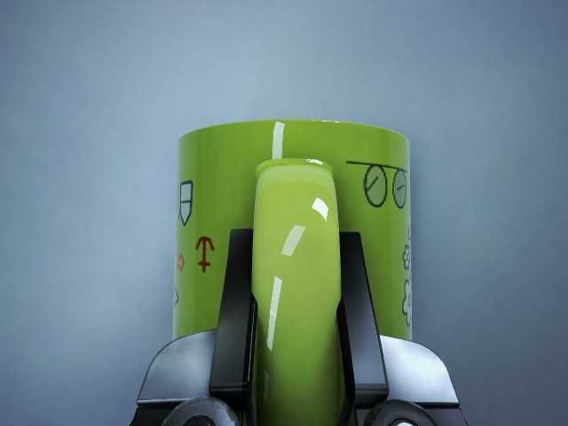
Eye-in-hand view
how much further is pixel (542, 206) than pixel (445, 388) from the cam
(Unit: millimeters)
Answer:
126 mm
is pixel (345, 77) nearer to camera compared to pixel (251, 157)
Answer:
no
Quick one: depth of pixel (242, 18) in millimeters?
Answer:
202 mm
Depth estimate for pixel (0, 161), please. (Unit: millimeters)
Answer:
203 mm
